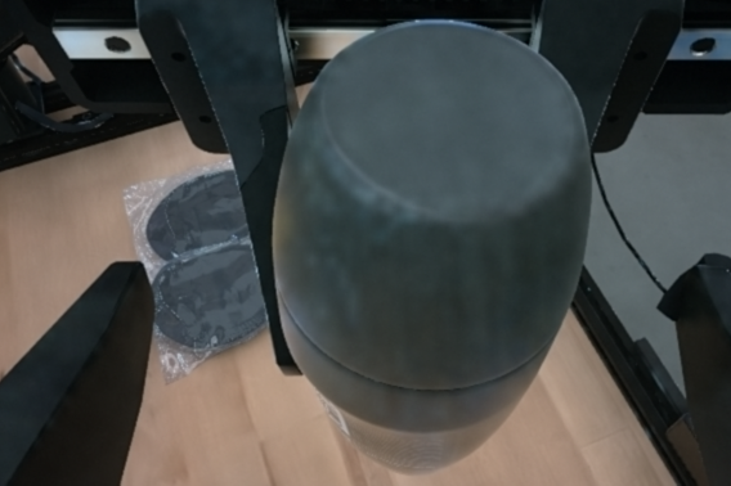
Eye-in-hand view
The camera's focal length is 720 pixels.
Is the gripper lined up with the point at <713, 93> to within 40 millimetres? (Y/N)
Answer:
N
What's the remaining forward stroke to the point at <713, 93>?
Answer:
Approx. 87 millimetres
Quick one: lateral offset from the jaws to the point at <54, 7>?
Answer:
84 millimetres to the left
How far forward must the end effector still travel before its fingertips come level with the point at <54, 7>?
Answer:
Approx. 82 millimetres
